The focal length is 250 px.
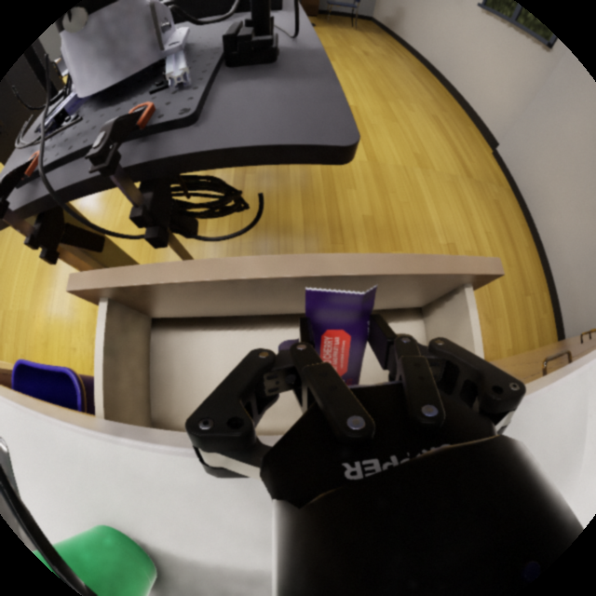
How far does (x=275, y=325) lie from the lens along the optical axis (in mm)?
295

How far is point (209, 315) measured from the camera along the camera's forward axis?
288 mm

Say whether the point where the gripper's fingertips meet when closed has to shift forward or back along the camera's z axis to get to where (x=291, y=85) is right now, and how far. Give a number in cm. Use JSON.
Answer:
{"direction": "forward", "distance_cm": 4.3}

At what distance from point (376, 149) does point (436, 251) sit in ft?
2.384

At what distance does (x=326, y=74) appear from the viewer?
0.227 m

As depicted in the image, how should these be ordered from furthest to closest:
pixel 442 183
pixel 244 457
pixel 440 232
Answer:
1. pixel 442 183
2. pixel 440 232
3. pixel 244 457

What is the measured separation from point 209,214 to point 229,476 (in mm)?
283

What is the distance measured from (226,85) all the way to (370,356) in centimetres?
36.4

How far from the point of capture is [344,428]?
66 mm

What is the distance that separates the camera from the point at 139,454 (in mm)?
105

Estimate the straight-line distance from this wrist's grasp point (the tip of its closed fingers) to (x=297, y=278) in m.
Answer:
0.048

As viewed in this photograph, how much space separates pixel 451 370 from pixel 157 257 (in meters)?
1.217

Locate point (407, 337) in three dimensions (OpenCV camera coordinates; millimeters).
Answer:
(58, 21, 125)

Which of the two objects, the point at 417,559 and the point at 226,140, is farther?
the point at 226,140

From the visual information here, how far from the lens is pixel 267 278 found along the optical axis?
0.184 meters

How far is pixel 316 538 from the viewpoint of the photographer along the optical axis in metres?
0.031

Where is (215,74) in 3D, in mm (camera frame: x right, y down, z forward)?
(-102, -276, 215)

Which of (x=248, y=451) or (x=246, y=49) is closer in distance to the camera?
(x=248, y=451)

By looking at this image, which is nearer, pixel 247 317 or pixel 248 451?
pixel 248 451

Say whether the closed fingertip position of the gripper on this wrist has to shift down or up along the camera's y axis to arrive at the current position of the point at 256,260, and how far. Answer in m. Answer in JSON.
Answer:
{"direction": "up", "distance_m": 0.049}

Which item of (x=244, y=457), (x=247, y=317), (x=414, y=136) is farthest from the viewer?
(x=414, y=136)

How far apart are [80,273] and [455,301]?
0.378 meters

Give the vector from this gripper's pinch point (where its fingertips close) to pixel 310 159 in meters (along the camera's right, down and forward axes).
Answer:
(-0.017, -0.142, 0.030)

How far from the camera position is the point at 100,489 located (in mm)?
94

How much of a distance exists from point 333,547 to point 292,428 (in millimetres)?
49

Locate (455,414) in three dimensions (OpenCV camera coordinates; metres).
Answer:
(0.057, 0.042, 0.072)

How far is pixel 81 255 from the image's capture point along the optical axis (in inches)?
13.18
